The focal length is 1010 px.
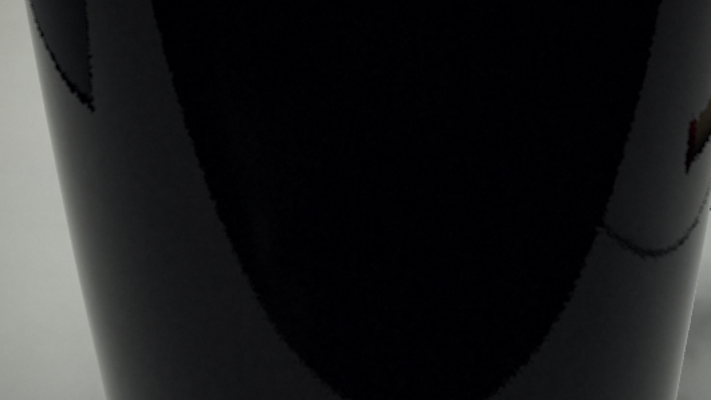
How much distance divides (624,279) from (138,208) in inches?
1.96

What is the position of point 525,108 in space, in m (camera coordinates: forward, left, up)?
(0.088, -0.015, 0.008)

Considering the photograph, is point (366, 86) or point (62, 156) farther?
point (62, 156)

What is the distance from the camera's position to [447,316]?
0.10 metres

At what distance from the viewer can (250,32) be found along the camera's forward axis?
0.09 meters

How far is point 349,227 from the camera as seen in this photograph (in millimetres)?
92

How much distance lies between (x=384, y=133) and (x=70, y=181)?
0.04 meters

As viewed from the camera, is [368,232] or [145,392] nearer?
[368,232]

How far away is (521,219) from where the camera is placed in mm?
93

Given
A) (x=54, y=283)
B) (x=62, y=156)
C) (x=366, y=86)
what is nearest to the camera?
(x=366, y=86)

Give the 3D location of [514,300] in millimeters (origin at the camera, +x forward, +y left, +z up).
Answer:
(97, -15, -10)

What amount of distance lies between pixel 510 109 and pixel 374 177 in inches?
0.52

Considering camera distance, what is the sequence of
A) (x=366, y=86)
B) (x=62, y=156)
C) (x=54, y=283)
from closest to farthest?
(x=366, y=86) → (x=62, y=156) → (x=54, y=283)

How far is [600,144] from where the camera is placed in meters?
0.09

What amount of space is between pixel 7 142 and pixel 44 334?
94mm

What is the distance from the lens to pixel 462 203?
9.1 centimetres

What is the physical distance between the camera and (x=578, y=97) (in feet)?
0.29

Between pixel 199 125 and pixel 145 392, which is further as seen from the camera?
pixel 145 392

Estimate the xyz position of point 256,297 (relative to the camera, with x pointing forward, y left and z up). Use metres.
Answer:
(0.098, 0.010, -0.009)

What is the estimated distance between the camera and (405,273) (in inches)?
3.70

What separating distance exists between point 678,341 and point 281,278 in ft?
0.17

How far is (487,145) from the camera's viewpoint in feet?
0.29
